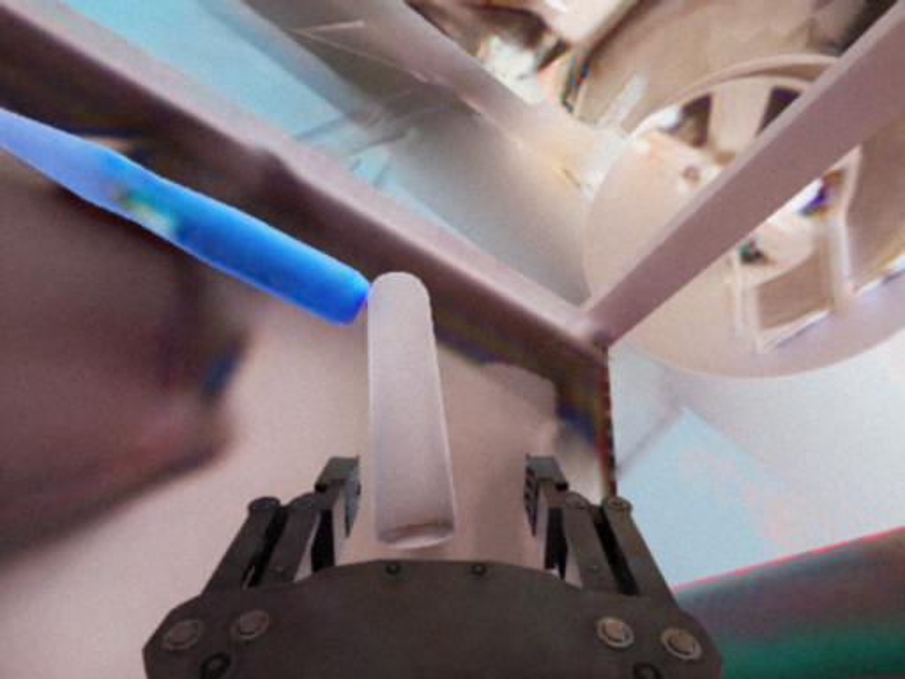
Q: What is the real-world size of the grey-brown cylinder at its longest?
A: close to 0.132 m
Q: Across, is the grey-brown cylinder bigger than 0.02 m? True or false?
A: true
Q: The blue screwdriver @ column 62, row 152 is how far from the grey-brown cylinder @ column 402, row 418?
A: The distance is about 0.191 m.
